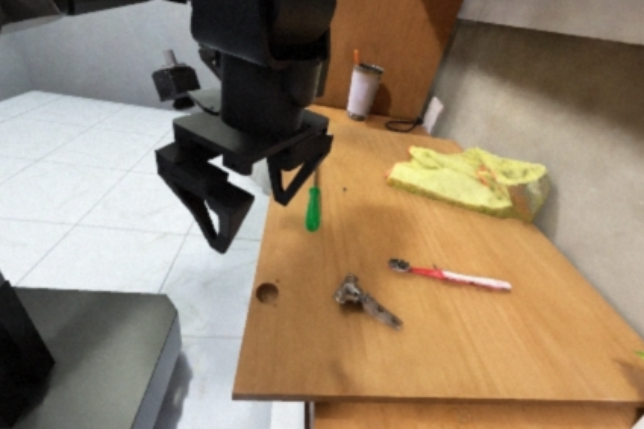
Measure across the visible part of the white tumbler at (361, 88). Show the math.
Physical size ≈ 18.6 cm
Edges: (351, 119), (369, 65)
Size in pixels = √((369 − 351)² + (119 − 65)²) = 57 px
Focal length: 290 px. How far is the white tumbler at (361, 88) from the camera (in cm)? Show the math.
Distance = focal length × physical size ÷ size in pixels = 290 × 18.6 ÷ 57 = 94.6 cm
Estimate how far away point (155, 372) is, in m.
0.837
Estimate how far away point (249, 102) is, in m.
0.176
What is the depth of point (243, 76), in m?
0.169
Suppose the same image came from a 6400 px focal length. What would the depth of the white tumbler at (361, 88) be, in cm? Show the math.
Distance = focal length × physical size ÷ size in pixels = 6400 × 18.6 ÷ 57 = 2088.4 cm
